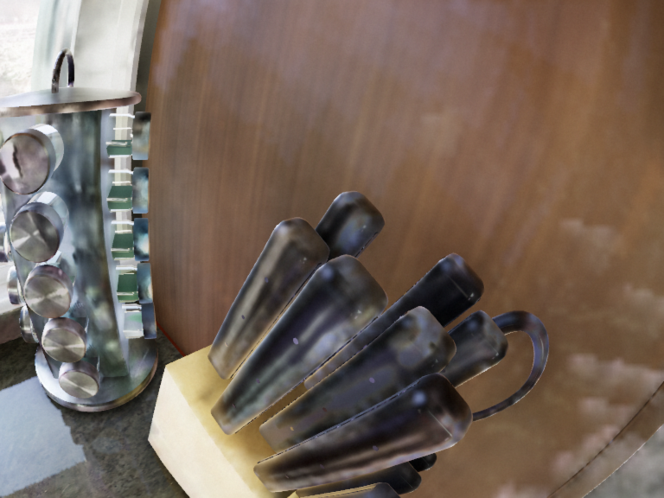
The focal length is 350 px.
Between the knife block scissors at (x=532, y=321) and pixel (x=367, y=444), what's the distance in centimeters?
=> ~9.5 centimeters
Estimate the distance between the camera and pixel (x=367, y=444). (Unit: centimeters)
=> ~8.3 centimeters
7.4 centimeters — is the knife block scissors at (x=532, y=321) closer than that to the camera? (Y/N)
=> N
depth of pixel (x=57, y=68)
(Unit: centimeters)
=> ~19.0 centimeters
How long would a straight line from pixel (x=245, y=378) to pixel (x=435, y=448) be in centimeters?
=> ~7.1 centimeters
